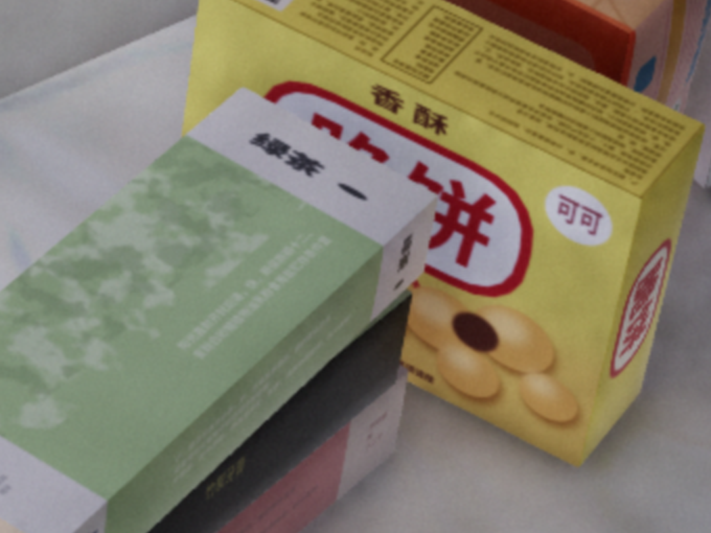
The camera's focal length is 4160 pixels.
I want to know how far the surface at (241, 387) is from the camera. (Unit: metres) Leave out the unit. 1.15
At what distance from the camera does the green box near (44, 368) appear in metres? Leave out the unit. 1.14
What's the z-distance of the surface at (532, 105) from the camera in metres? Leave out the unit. 1.24
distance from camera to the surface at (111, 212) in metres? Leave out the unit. 1.19
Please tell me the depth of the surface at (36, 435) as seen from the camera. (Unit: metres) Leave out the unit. 1.12
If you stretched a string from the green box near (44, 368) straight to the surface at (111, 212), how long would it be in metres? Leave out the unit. 0.07
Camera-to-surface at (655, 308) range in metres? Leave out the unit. 1.28
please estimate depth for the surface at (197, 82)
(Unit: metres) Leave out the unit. 1.28
